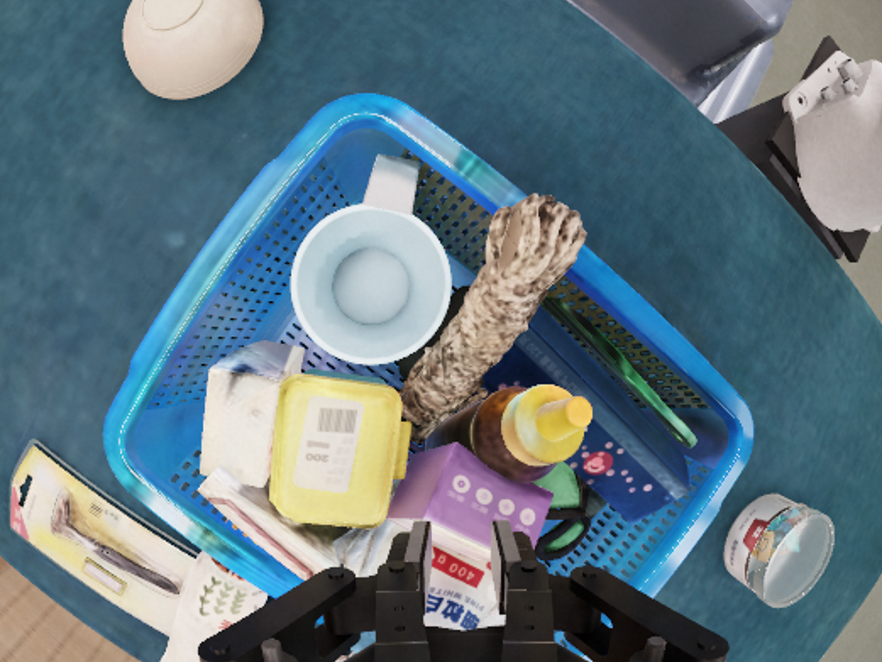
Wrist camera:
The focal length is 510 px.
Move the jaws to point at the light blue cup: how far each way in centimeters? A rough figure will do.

6 cm to the left, then 13 cm up.

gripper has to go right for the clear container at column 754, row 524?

Yes.

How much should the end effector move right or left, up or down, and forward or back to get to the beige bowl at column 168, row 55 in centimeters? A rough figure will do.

20 cm to the left, then 27 cm up, then 11 cm forward.

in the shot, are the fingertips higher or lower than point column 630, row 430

Lower.

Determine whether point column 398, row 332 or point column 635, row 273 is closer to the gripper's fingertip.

Point column 398, row 332.

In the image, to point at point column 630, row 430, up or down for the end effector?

Up.

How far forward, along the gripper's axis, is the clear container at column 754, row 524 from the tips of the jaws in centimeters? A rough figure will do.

Roughly 21 cm.

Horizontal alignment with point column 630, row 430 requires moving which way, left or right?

Right.

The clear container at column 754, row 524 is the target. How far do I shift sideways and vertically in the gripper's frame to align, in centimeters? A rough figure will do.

28 cm to the right, then 11 cm down.

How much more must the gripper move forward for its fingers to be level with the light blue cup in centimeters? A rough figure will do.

Roughly 17 cm.

